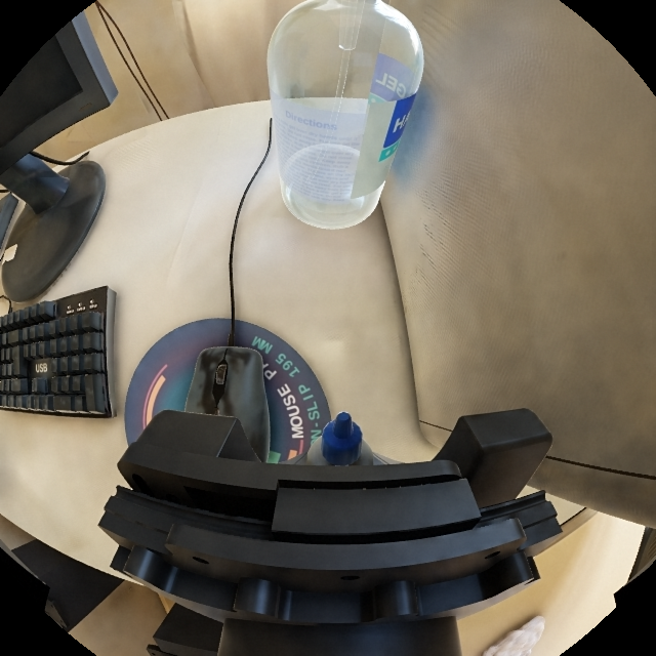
Distance of the clear plastic bottle at (x=326, y=45) from the lens? Report lengths in cm. Just the number.
Answer: 8.2
Which one is less deep in the scene, the spot at (x=290, y=399) or the spot at (x=444, y=172)?
Answer: spot at (x=444, y=172)
More than 8 cm between the camera and the black keyboard at (x=51, y=353)? Write 1 for yes and 0 for no.
Answer: 1
Determine whether the spot at (x=387, y=147) is positioned farther from the camera than the spot at (x=455, y=191). Write 1 for yes and 0 for no.
Answer: 1
Which one's nearer, the spot at (x=613, y=419) or the spot at (x=293, y=335)?
Answer: spot at (x=613, y=419)
Give me the range from the camera to the spot at (x=308, y=339). Report lengths in cm. Just the number.
Answer: 22.9
